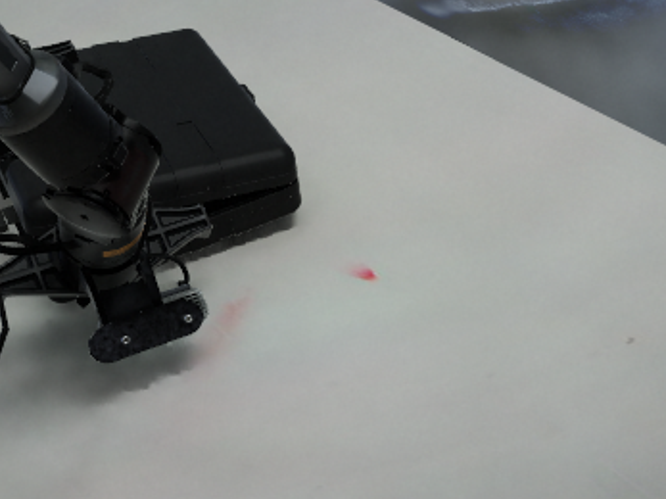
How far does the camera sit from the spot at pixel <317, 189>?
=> About 52.5 inches
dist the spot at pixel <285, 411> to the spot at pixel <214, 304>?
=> About 6.3 inches
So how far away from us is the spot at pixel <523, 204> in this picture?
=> About 49.4 inches
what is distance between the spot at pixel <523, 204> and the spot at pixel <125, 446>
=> About 15.1 inches
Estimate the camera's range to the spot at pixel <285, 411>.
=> About 42.2 inches
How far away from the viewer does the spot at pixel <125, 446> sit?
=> About 42.1 inches
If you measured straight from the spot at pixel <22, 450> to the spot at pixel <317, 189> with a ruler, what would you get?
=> About 14.4 inches
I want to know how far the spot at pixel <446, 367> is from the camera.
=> About 42.7 inches
